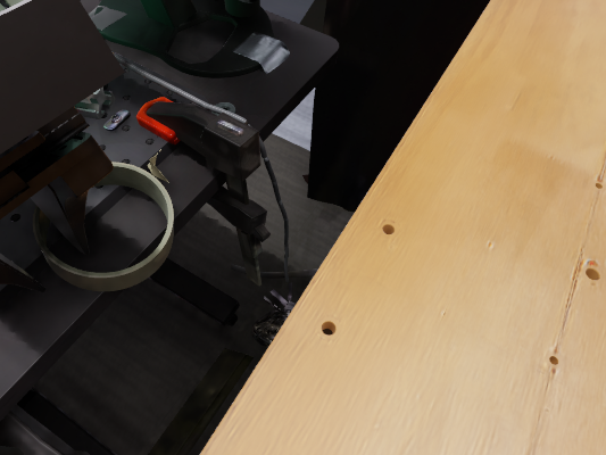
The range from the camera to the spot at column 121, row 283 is 0.25 m.
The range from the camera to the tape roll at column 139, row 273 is 0.25 m.
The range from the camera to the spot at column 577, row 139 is 0.32 m.
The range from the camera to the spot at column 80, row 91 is 0.11 m.
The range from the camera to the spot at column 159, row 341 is 1.08 m.
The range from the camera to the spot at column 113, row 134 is 0.31 m.
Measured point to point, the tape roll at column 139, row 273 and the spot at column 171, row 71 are 0.21 m apart.
